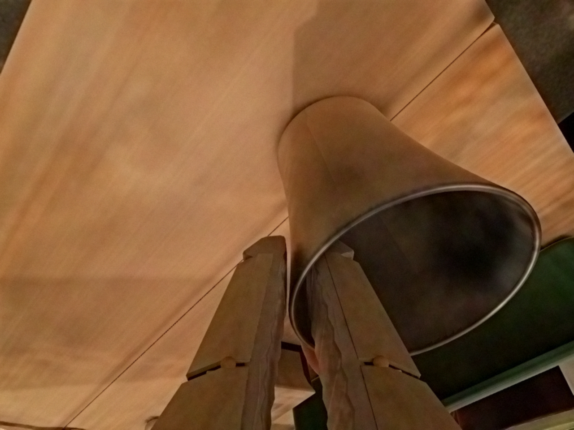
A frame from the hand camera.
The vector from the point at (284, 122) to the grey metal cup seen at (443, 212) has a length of 81 millimeters.
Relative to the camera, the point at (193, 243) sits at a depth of 212 millimeters.
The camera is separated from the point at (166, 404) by 352 millimeters.
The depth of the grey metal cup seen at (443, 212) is 143 millimeters.
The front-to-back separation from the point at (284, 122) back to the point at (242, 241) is 49 millimeters.
